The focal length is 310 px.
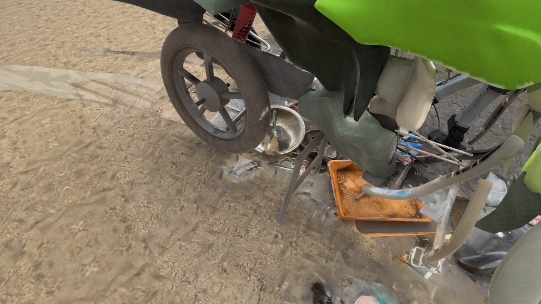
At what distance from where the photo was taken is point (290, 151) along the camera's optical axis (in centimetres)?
136.9

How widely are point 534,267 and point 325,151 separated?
0.836 m

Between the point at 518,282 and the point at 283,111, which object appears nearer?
the point at 518,282

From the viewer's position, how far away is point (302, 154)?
3.289ft

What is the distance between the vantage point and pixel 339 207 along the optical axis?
1.189 meters

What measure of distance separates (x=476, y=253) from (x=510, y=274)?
1.429 feet

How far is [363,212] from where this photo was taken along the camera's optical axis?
121.1 cm

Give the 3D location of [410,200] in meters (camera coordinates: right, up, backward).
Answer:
(0.564, -0.197, -1.239)

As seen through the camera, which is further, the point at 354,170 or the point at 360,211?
the point at 354,170

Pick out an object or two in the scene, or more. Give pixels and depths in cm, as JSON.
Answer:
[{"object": "brush", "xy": [272, 148], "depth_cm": 141.1}]

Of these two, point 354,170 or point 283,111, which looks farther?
point 283,111

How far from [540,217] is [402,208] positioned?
1.552 ft

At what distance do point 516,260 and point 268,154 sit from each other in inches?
35.86

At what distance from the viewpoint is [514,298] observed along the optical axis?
69.6 centimetres

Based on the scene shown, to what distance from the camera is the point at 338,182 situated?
4.290 ft

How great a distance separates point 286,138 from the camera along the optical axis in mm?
1488

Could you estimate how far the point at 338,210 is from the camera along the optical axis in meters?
1.173

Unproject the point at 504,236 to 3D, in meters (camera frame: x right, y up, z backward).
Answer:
(0.861, -0.310, -1.128)
